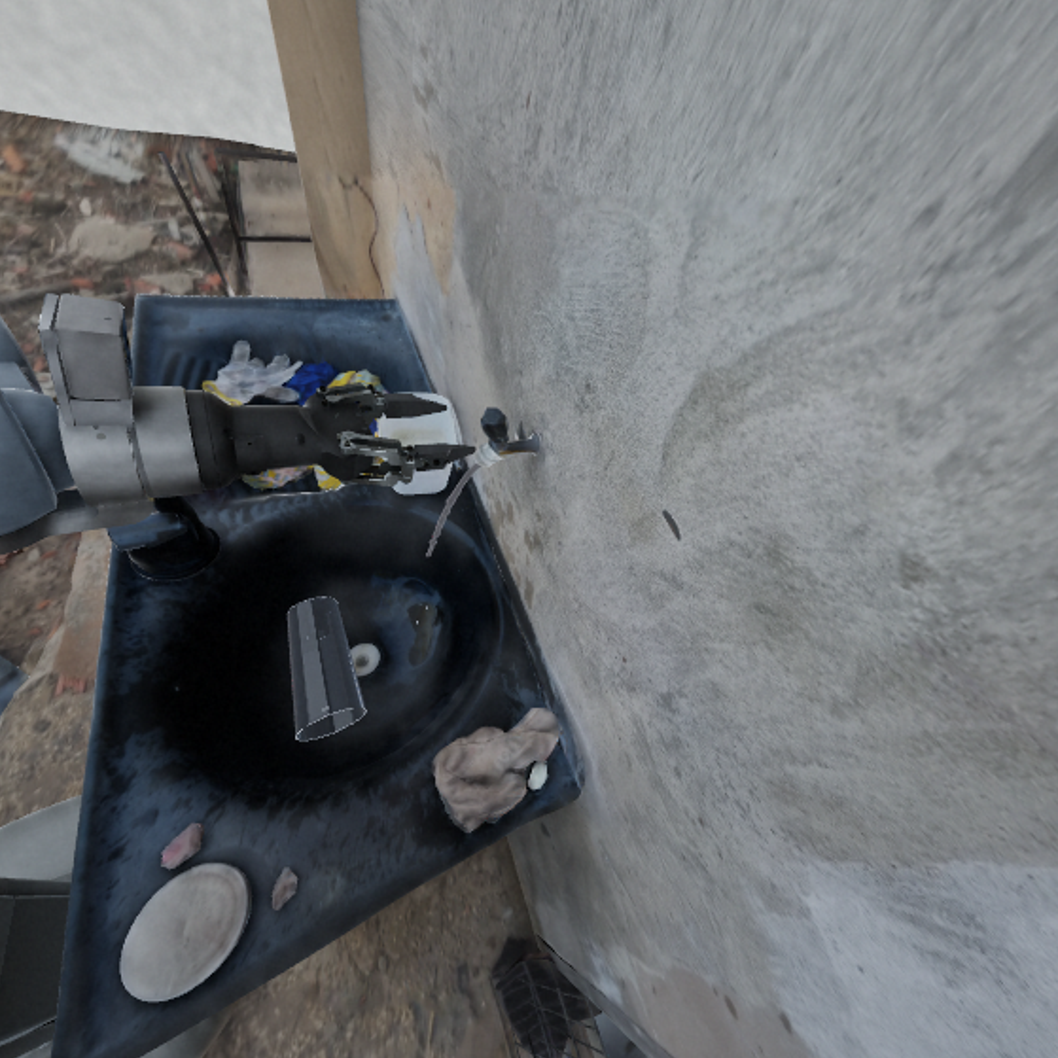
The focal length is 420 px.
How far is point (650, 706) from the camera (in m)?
0.384
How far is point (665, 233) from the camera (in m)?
0.257
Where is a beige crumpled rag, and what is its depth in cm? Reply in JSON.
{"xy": [489, 758], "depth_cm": 54.2}
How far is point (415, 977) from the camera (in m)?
1.001
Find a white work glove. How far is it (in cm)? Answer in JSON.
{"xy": [237, 381], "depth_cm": 88.4}
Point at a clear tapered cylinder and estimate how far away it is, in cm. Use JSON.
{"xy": [311, 650], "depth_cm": 67.4}
